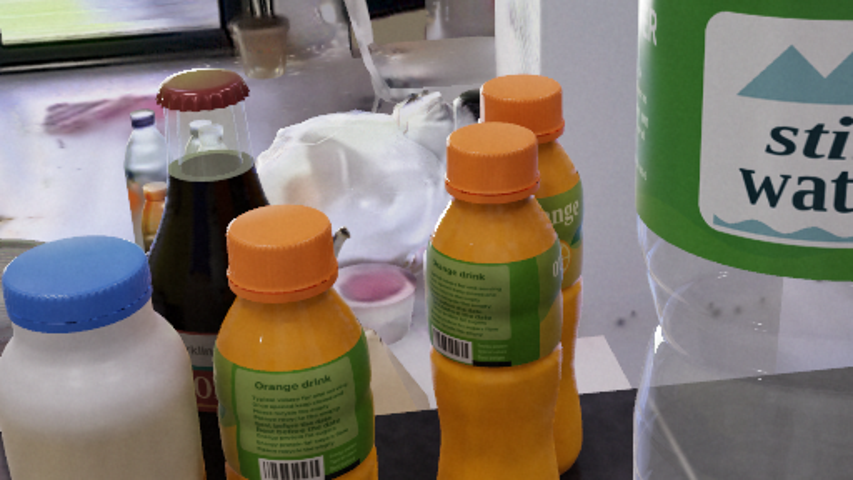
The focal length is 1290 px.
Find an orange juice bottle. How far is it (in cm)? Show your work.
Pixel: (510, 292)
Endpoints: (429, 337), (561, 337)
Size in pixels = 561 - 429 = 132 px
Real size ≈ 4.6 cm
Distance = focal length * real size / size in pixels = 1290 * 4.6 / 132 = 45.0 cm
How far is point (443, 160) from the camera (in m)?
1.60
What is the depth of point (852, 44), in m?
0.19
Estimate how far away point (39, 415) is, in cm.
34.4
